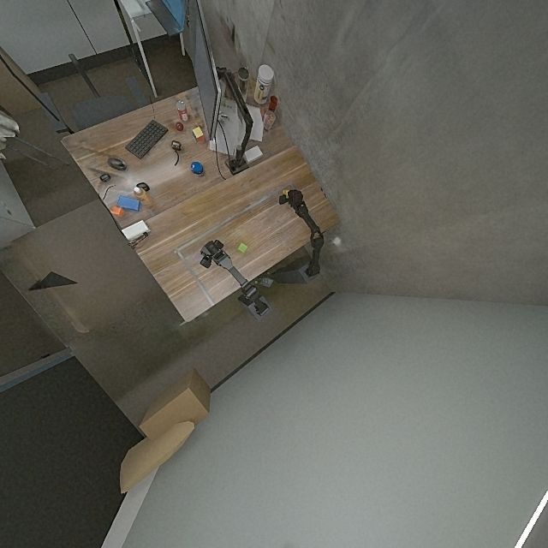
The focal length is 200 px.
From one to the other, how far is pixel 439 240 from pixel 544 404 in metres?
0.81

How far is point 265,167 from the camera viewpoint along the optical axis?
1.61 metres

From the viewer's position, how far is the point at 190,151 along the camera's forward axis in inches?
59.09

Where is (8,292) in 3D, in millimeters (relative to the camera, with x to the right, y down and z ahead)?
(-2288, 159, 1746)

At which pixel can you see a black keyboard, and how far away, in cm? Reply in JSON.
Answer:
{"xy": [143, 147], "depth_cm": 139.5}

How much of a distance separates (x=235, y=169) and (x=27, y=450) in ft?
7.36

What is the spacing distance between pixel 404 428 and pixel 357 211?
1.35 metres

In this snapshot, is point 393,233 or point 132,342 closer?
point 393,233

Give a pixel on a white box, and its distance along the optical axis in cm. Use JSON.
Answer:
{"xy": [134, 232], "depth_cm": 130.3}

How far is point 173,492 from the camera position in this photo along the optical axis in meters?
1.26

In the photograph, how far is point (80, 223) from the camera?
198.8 centimetres

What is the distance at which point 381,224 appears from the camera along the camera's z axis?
1.46m

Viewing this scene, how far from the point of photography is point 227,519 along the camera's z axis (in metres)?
0.94

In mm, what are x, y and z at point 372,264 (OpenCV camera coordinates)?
(858, -85, 1755)

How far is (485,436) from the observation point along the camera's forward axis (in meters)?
0.69

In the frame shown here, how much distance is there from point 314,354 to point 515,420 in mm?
1122

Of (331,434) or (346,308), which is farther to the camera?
(346,308)

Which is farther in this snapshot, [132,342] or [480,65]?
[132,342]

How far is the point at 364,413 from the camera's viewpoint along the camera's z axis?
1.00m
